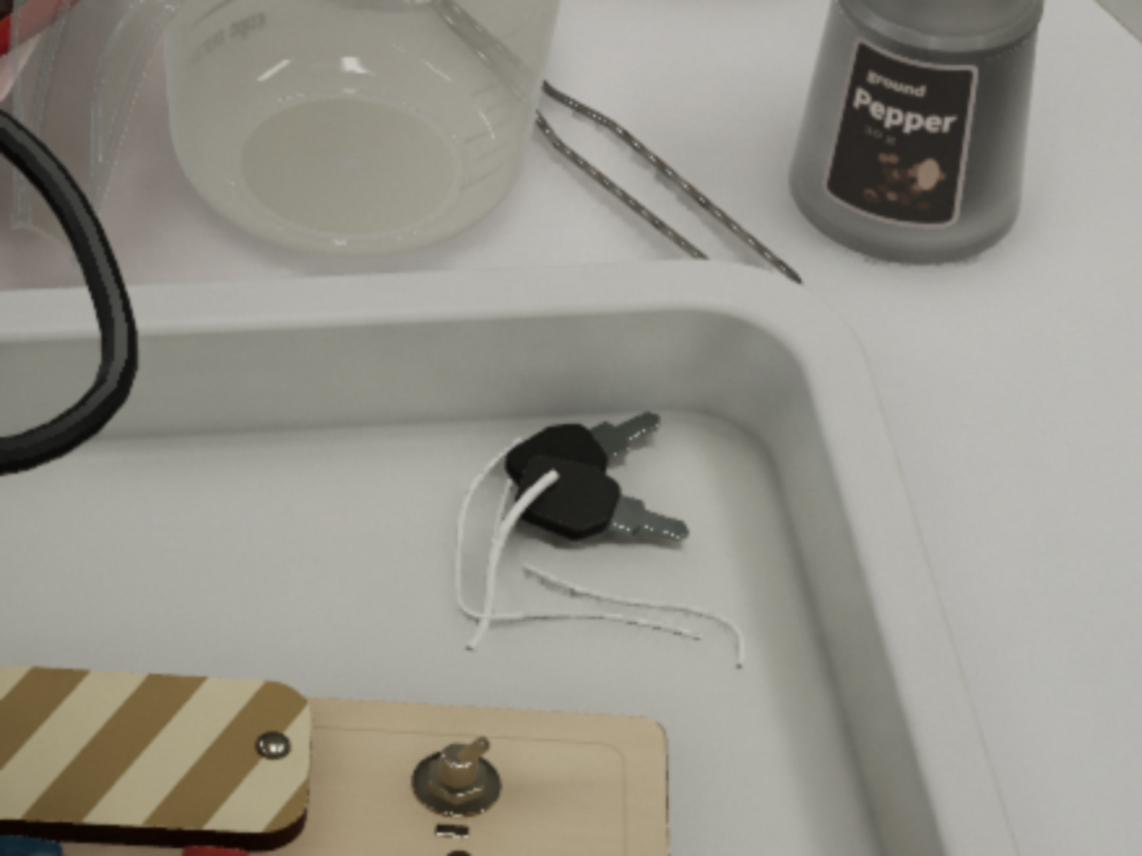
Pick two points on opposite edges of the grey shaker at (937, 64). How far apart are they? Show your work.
Actual size ≈ 4.1 cm
Opposite edges: (816, 50), (1032, 75)
Size in pixels = √((1032 - 816)² + (75 - 50)²) = 217 px
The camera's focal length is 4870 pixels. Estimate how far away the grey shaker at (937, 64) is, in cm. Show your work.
Depth = focal length × actual size / size in pixels = 4870 × 4.1 / 217 = 92.0 cm
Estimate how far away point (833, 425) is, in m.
0.839
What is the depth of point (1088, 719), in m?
0.836
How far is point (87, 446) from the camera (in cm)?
84.7
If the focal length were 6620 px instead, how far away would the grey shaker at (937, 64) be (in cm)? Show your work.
Depth = focal length × actual size / size in pixels = 6620 × 4.1 / 217 = 125.1 cm
